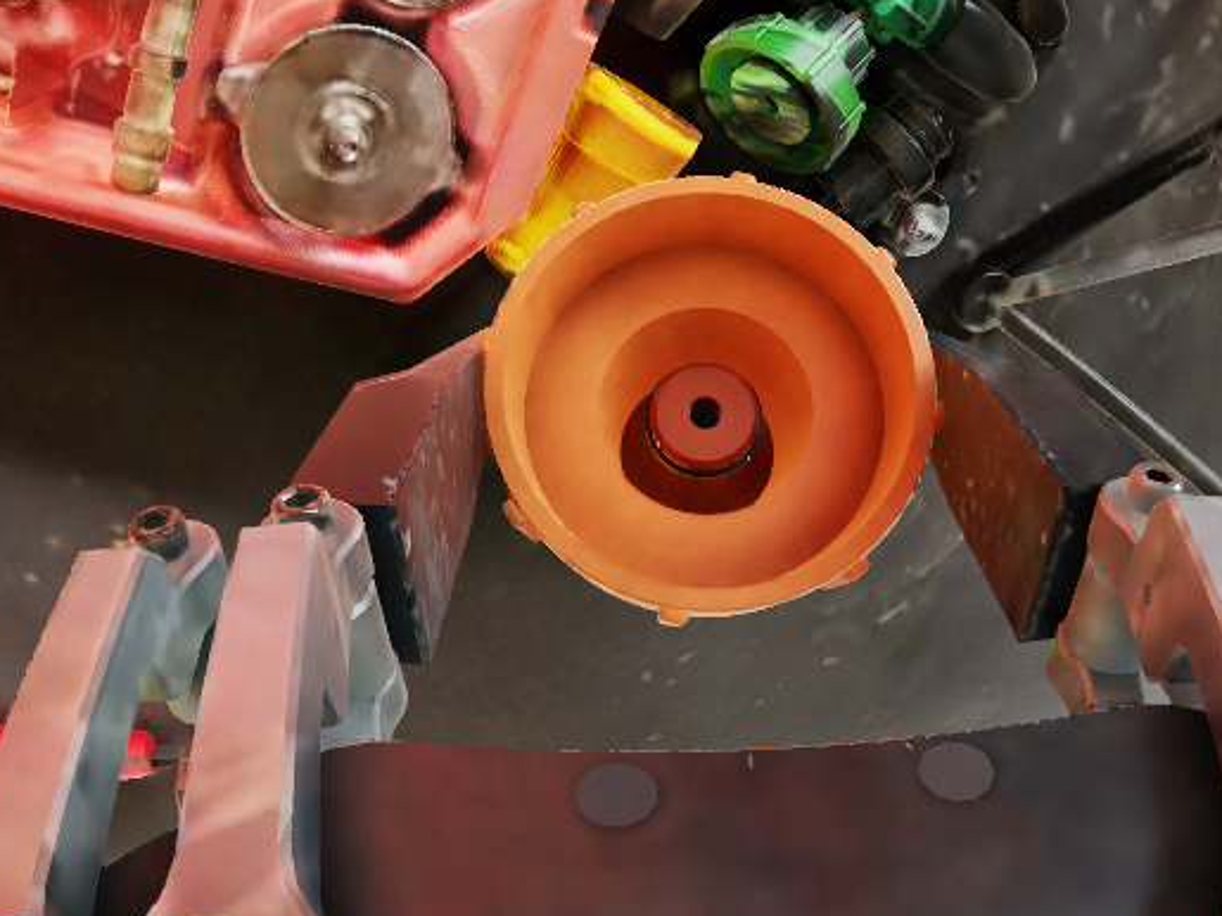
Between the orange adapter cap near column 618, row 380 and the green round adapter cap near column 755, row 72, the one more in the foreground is the orange adapter cap.
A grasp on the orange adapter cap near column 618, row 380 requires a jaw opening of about 2.4 inches.
